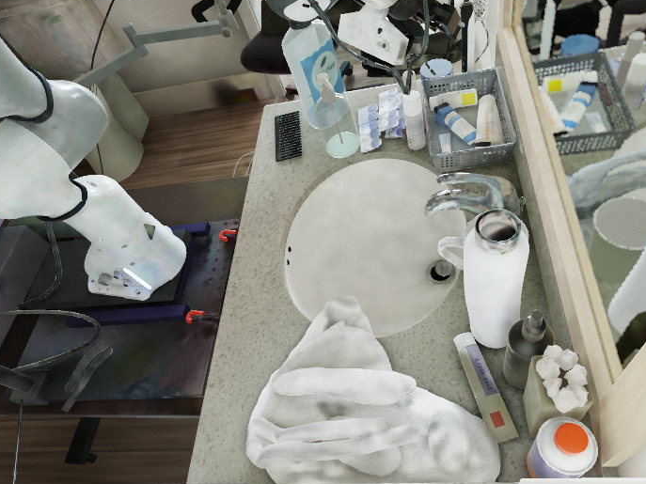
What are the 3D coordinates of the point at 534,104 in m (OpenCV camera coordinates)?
(0.343, -0.220, 0.738)

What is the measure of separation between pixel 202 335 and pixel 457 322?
0.517 m

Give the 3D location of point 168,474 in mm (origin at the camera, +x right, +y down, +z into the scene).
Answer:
(-543, 827, 1624)

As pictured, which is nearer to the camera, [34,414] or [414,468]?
[414,468]

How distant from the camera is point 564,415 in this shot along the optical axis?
19.35 inches

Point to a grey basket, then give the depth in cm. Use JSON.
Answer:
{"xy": [464, 153], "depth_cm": 84.1}

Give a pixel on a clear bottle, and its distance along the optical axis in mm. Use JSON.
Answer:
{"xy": [342, 133], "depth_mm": 935}

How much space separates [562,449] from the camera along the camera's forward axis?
43.5cm

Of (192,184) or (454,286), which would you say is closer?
(454,286)

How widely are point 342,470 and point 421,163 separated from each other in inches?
23.55

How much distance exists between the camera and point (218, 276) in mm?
1022

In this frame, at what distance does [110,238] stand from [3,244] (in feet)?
1.556

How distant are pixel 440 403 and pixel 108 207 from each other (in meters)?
0.648

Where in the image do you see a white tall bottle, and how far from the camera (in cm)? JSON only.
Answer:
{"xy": [507, 258], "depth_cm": 49.2}

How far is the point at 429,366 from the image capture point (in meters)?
0.674

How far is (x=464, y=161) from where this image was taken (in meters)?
0.861

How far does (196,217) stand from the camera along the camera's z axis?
1173mm

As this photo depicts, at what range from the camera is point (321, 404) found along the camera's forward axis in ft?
2.194

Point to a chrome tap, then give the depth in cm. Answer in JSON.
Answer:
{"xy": [506, 196], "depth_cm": 71.7}

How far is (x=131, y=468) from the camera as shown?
5.495 ft

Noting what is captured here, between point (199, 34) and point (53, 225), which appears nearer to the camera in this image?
point (199, 34)
